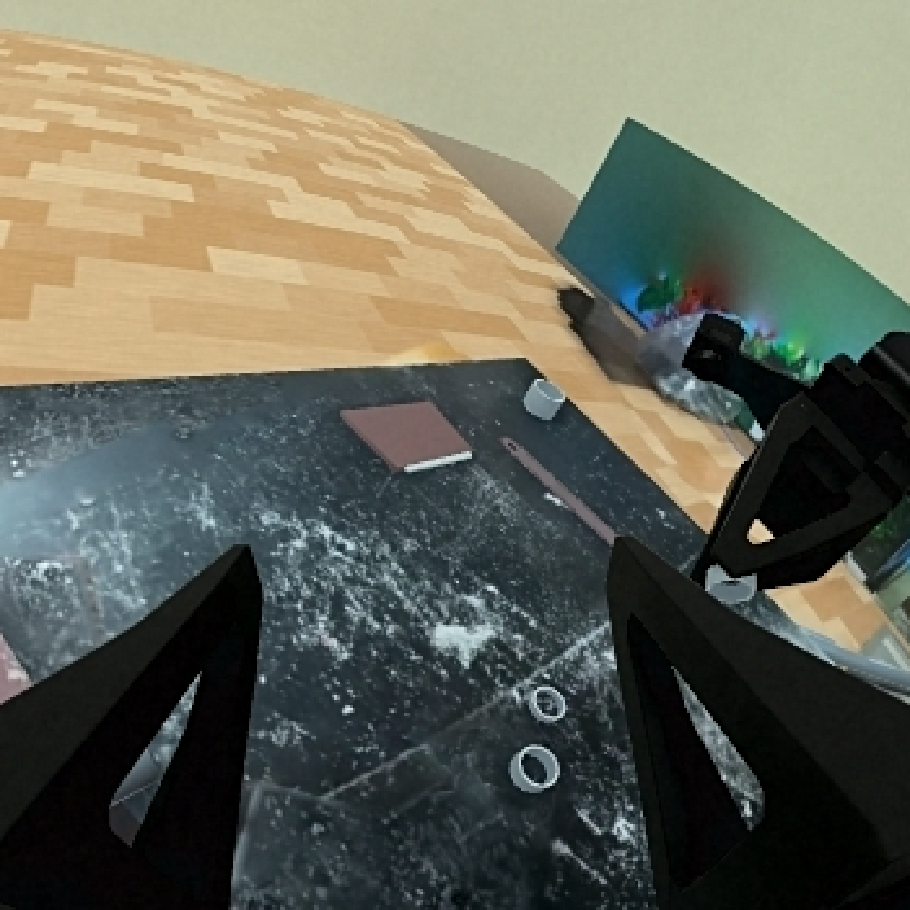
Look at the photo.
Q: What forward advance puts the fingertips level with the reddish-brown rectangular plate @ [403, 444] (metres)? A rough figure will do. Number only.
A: 0.23
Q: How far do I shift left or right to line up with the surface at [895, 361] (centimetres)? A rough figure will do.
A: 24 right
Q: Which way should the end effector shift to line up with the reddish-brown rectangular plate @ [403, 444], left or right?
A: left
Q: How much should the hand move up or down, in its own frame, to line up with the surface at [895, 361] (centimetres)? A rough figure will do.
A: 3 down
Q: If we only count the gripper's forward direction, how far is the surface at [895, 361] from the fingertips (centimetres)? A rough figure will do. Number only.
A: 14
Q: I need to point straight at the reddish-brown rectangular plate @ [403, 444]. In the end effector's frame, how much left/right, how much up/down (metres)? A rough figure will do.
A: 0.02 left / 0.13 down
